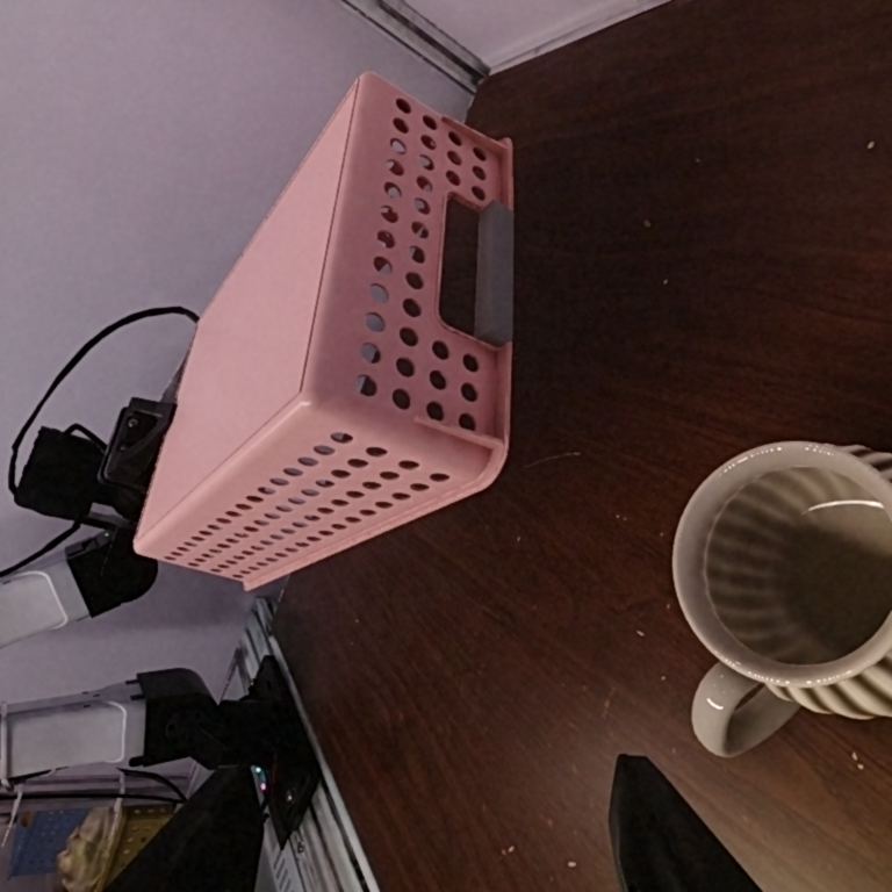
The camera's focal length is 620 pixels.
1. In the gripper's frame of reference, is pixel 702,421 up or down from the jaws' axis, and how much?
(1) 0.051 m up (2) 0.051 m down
(2)
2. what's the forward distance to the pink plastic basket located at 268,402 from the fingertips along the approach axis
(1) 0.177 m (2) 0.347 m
(1)
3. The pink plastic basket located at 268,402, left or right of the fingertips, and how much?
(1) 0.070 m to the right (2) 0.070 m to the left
(2)
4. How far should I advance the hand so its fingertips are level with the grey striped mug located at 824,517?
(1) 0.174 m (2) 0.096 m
(1)
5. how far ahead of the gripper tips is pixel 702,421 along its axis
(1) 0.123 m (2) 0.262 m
(2)
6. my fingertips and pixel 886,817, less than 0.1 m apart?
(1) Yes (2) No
(2)
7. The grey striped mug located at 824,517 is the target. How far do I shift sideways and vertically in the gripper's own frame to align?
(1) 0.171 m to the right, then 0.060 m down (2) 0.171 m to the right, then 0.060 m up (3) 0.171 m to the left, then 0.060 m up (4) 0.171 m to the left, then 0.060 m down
(1)
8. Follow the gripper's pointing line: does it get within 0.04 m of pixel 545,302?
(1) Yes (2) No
(2)
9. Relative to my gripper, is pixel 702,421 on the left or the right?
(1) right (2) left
(1)
